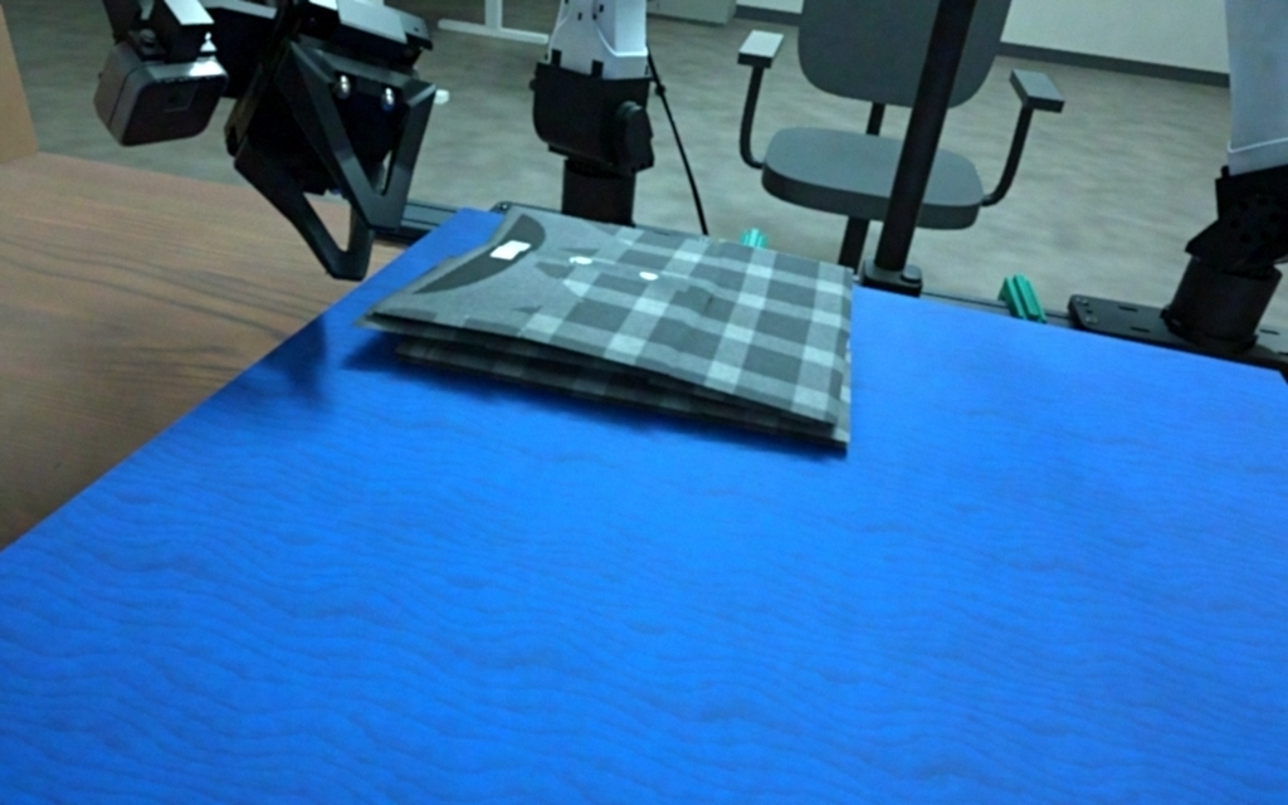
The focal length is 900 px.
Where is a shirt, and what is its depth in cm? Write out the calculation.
Position in the image: (740, 326)
Endpoints: (421, 274), (850, 356)
Apparent span = √((850 - 421)² + (356 - 274)²) = 437 px
Actual span ≈ 21.4 cm
Depth = focal length × actual span / apparent span = 900 × 21.4 / 437 = 44.1 cm
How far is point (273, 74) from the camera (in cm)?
38.7
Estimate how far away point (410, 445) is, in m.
0.367
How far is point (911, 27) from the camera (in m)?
2.068
